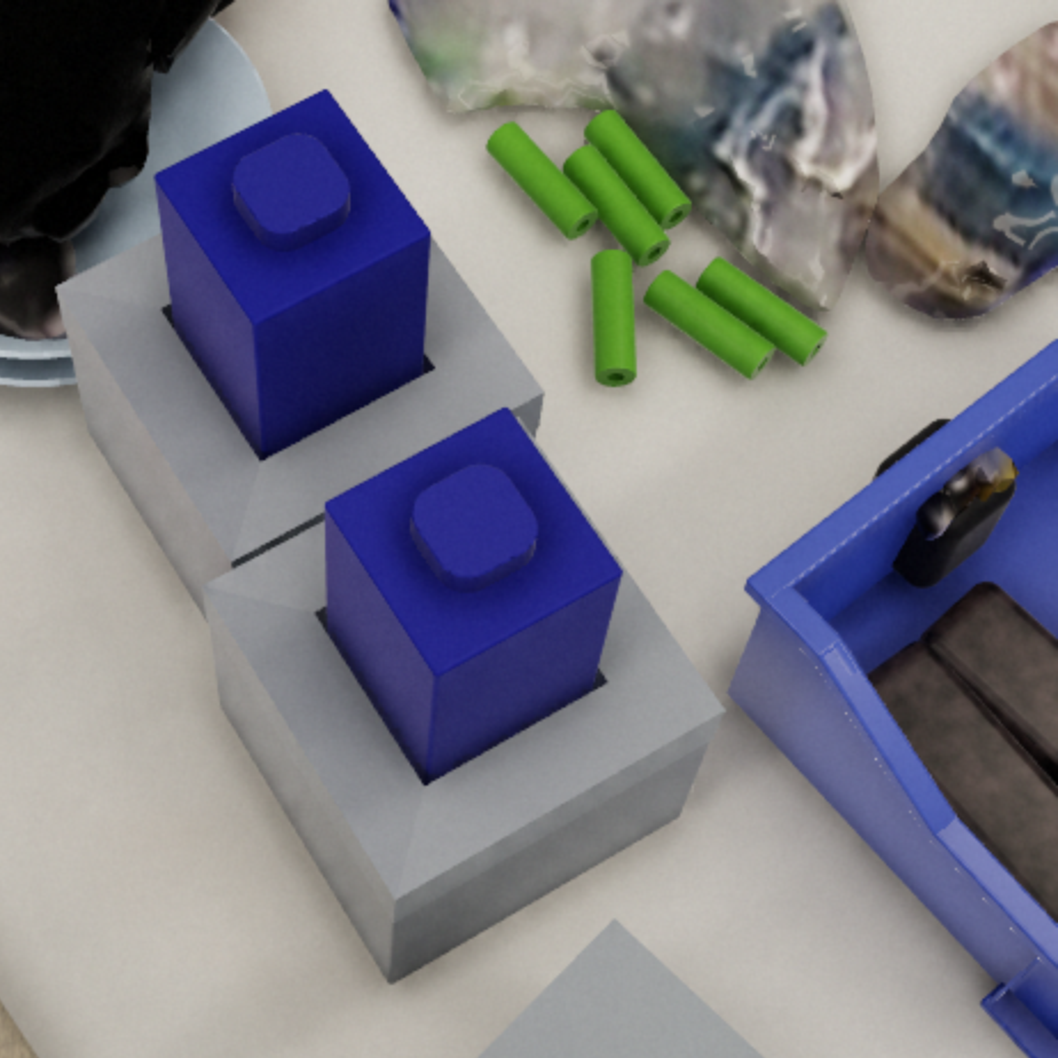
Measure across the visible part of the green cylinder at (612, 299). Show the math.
True size ≈ 4.1 cm
Edges: (611, 249), (615, 386)
Apparent size = √((615 − 611)² + (386 − 249)²) = 137 px
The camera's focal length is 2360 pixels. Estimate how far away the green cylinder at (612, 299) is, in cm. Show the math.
Depth = focal length × true size / apparent size = 2360 × 4.1 / 137 = 70.6 cm
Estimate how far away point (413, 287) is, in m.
0.560
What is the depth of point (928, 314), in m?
0.692
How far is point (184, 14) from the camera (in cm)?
68.5
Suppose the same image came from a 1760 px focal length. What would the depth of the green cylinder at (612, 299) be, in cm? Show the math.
Depth = focal length × true size / apparent size = 1760 × 4.1 / 137 = 52.7 cm
